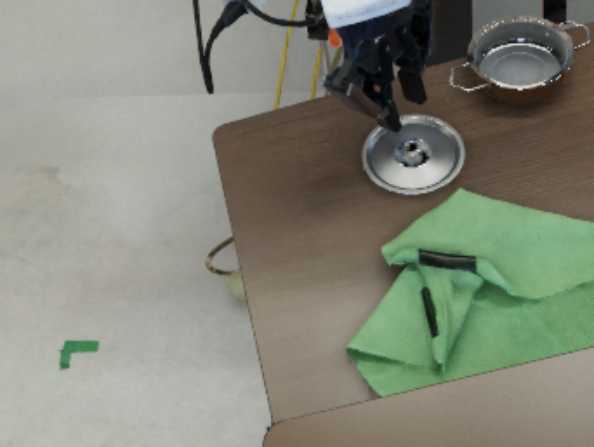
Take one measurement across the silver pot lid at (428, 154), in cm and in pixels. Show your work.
Actual size ≈ 9.9 cm
Endpoints: (361, 154), (465, 154)
Size in pixels = 465 − 361 = 104 px
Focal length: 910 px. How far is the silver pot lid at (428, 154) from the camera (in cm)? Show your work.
Depth = focal length × actual size / size in pixels = 910 × 9.9 / 104 = 86.6 cm
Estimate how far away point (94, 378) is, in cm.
164.4
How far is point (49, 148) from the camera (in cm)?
203.4
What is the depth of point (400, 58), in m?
0.853
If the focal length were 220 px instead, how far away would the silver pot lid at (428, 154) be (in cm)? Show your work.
Depth = focal length × actual size / size in pixels = 220 × 9.9 / 104 = 20.9 cm
